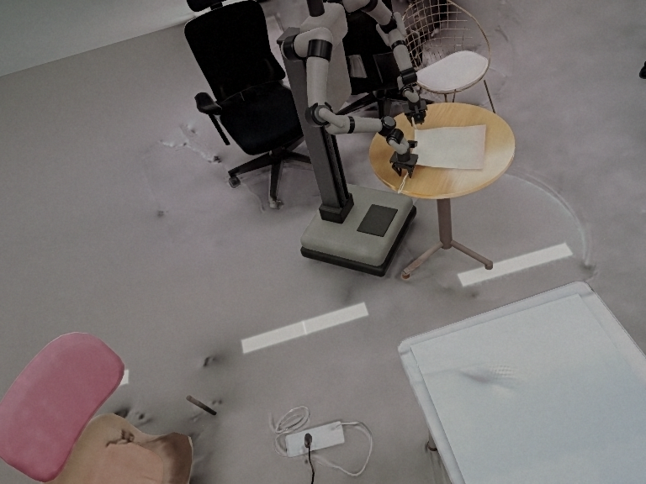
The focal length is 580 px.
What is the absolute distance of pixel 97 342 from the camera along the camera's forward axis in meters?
2.176

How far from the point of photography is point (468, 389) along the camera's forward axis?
1638 mm

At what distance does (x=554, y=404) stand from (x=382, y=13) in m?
1.655

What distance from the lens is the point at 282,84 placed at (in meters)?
3.608

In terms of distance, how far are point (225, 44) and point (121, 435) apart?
7.002ft

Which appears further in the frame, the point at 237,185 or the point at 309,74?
the point at 237,185

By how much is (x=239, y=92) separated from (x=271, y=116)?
1.230 ft

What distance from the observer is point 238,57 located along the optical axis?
3340 mm

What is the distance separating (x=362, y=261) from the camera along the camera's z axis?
2.891 meters

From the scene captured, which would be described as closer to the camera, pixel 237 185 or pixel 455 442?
pixel 455 442

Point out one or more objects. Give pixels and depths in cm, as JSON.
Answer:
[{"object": "white power strip", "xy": [313, 442], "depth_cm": 244.6}, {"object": "cream cloth drawstring bag", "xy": [440, 147], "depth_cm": 244.3}, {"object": "wire chair", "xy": [458, 73], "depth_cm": 320.7}, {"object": "white table", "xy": [632, 350], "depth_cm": 162.7}]

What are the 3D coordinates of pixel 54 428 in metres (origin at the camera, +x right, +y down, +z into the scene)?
(-0.965, 0.672, 2.075)

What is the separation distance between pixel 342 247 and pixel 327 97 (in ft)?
2.685

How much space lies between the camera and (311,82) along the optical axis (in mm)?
2060

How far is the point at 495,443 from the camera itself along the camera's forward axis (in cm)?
152.4

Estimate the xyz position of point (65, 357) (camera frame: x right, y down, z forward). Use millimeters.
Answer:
(-933, 419, 2093)

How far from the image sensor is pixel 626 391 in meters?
1.546

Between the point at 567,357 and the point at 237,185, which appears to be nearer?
the point at 567,357
